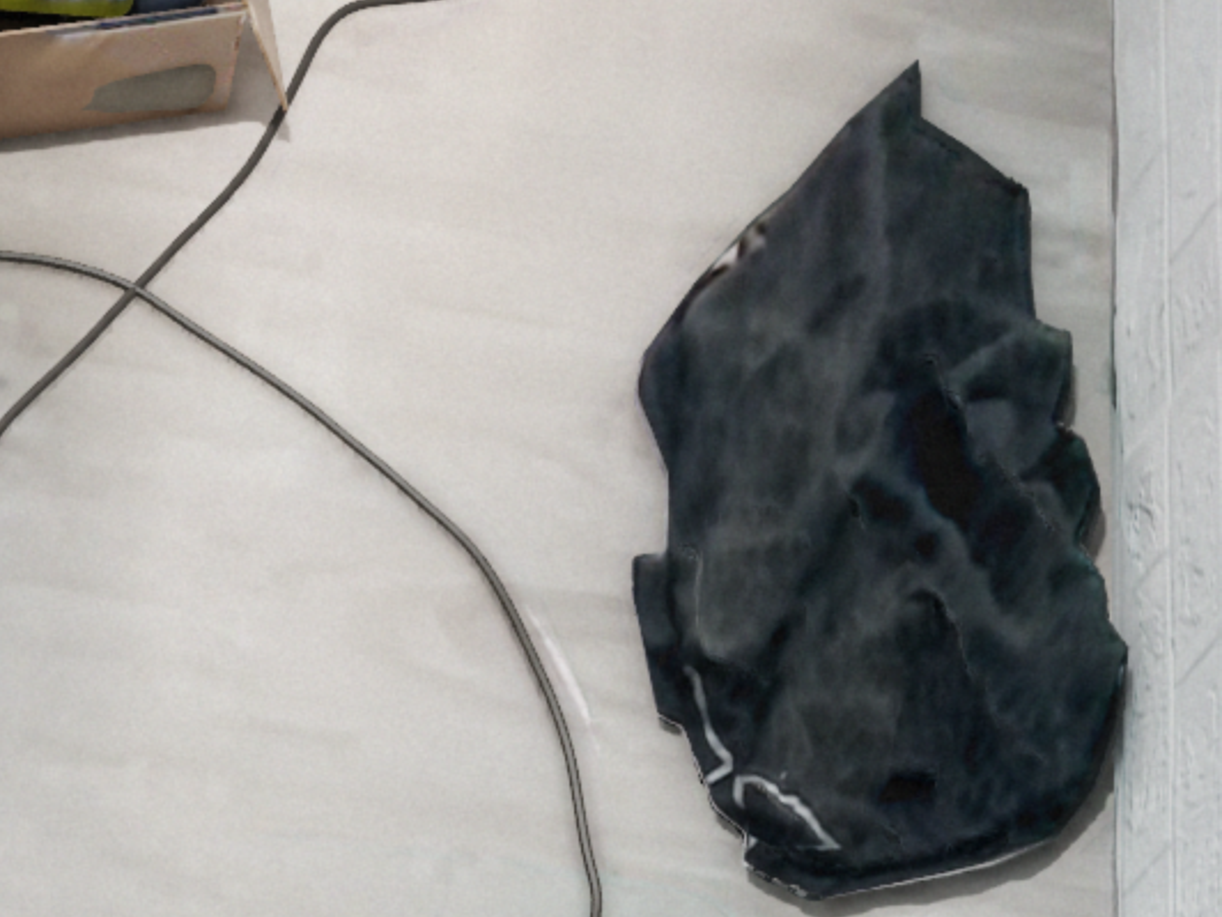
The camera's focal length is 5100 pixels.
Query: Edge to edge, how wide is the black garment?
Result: 0.26 metres
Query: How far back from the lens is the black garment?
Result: 2.92 metres
